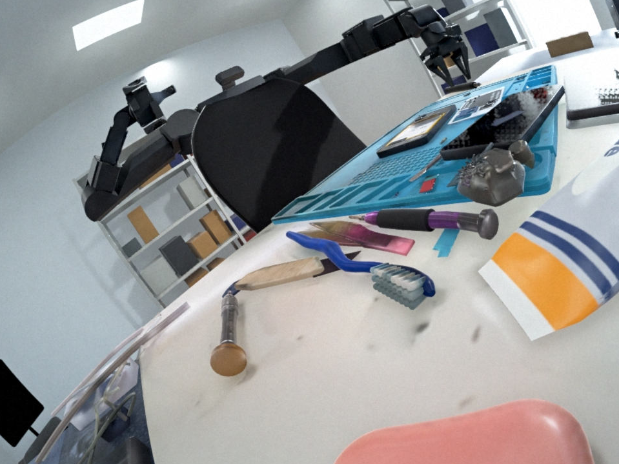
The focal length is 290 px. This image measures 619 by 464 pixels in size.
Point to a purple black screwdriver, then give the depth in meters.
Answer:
[446,219], 0.139 meters

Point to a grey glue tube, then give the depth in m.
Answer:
[555, 256], 0.073 m

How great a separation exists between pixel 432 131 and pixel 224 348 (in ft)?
1.02

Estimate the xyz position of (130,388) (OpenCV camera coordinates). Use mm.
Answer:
(-192, 169, 243)

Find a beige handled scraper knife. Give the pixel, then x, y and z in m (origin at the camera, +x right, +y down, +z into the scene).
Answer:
(303, 271), at (-0.004, 0.026, 0.190)

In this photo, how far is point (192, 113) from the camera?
835mm

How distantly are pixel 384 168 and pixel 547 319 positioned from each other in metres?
0.27

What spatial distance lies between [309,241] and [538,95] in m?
0.25

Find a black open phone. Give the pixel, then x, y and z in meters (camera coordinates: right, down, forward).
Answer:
[417, 133], at (0.132, -0.120, 0.327)

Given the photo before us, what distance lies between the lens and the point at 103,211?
72.3cm

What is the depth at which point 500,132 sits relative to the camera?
0.17 m

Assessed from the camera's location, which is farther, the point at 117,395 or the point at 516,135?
the point at 117,395

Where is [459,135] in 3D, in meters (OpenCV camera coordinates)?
(0.126, -0.080, 0.214)

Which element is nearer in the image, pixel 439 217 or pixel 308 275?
pixel 439 217

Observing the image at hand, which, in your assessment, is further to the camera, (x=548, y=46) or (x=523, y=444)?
(x=548, y=46)

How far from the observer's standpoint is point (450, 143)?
0.21 meters

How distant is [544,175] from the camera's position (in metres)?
0.12

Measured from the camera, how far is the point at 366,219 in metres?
0.20

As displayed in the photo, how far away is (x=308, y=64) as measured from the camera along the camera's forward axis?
0.88 metres

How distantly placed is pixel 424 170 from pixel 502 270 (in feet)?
0.47

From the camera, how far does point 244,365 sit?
13.4 centimetres
